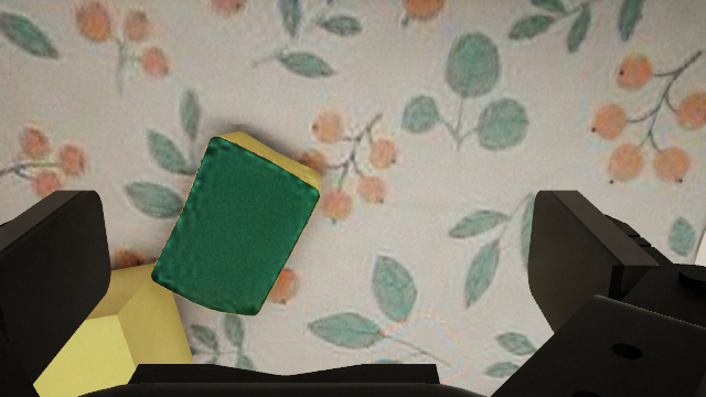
How far does pixel <222, 33> sit from pixel <581, 382>?
A) 21.8 centimetres B) 31.9 centimetres
Answer:
B
Pixel <697, 239> or pixel <581, 382>: which one is farther away from the camera?
A) pixel <581, 382> B) pixel <697, 239>
Answer:
B
How much extra distance from the camera does pixel <423, 315> have compared with pixel <580, 44>?
A) 5.2 centimetres B) 8.4 centimetres
Answer:
A
Estimate how far pixel <285, 57> lies from pixel <697, 239> in the physical scene.
A) 57.6 centimetres B) 26.4 centimetres C) 126.0 centimetres
Answer:
B
How far apart, point to point, are pixel <324, 175> and pixel <580, 44>?
A) 25.9 centimetres B) 5.9 centimetres C) 9.7 centimetres D) 15.9 centimetres
Answer:
D
